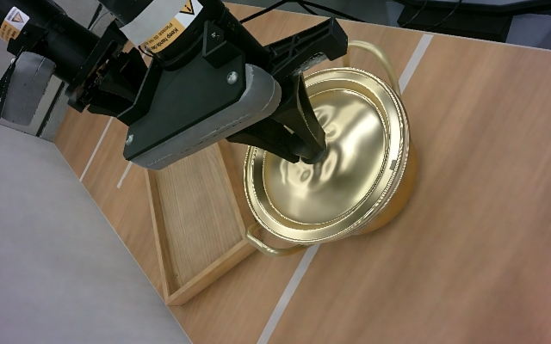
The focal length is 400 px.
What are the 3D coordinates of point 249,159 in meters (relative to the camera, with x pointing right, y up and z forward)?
(-0.027, 0.013, 0.412)

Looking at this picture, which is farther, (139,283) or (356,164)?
(139,283)

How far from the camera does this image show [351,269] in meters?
0.393

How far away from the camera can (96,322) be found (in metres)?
0.442

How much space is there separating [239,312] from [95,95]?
11.48 inches

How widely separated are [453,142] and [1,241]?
0.528 m

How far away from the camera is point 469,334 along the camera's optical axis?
312 millimetres

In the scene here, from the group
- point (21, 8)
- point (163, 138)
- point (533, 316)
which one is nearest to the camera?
point (163, 138)

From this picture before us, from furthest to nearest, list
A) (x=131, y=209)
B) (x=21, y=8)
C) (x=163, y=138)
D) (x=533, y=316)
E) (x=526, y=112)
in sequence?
(x=131, y=209)
(x=21, y=8)
(x=526, y=112)
(x=533, y=316)
(x=163, y=138)

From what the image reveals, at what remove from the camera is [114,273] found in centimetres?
56.1

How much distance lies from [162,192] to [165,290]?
16.3cm

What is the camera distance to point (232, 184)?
50.8 centimetres

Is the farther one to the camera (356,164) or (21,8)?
(21,8)

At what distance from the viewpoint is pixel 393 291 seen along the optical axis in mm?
360

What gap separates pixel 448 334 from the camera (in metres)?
0.322

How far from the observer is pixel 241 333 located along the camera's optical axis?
0.457 metres

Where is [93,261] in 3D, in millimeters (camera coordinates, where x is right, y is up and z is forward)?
(-257, -126, 564)

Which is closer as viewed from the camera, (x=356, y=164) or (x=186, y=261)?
(x=356, y=164)

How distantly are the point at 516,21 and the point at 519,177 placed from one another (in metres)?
0.696

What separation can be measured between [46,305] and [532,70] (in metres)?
0.522

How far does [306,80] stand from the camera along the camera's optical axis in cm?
39.8

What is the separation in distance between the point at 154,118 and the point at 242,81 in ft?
0.256

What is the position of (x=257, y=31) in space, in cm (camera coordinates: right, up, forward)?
(-2.7, 21.5, 60.9)
